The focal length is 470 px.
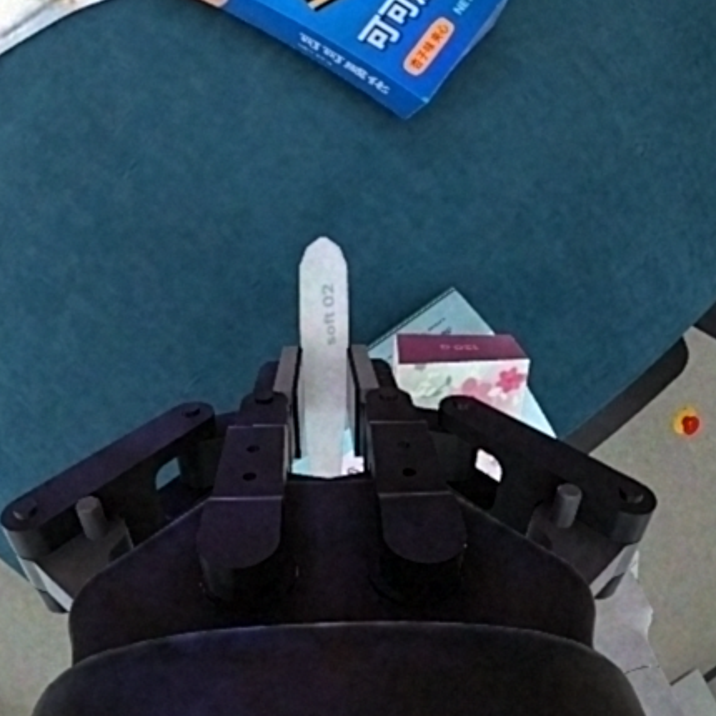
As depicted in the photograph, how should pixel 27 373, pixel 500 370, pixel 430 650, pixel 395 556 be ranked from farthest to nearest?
pixel 27 373 → pixel 500 370 → pixel 395 556 → pixel 430 650

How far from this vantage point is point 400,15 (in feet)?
0.655

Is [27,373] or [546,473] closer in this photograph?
[546,473]

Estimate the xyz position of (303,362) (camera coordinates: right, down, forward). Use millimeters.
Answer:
(-18, 1, 155)

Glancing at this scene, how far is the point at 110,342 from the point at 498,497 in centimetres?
29.6

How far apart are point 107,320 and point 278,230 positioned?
139 millimetres

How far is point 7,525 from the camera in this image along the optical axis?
0.065 m

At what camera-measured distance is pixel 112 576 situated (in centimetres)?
6.1

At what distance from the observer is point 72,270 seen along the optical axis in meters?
0.283

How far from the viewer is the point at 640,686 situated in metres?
0.266

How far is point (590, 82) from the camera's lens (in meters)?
0.260

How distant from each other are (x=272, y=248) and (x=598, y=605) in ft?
1.335

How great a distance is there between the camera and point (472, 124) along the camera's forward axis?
269 mm

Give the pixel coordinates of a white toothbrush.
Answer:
(322,263)

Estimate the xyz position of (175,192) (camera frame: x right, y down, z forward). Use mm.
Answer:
(-115, -107, 271)

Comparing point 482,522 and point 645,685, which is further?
point 645,685

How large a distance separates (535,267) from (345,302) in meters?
0.212

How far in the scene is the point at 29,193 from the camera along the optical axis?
0.257m
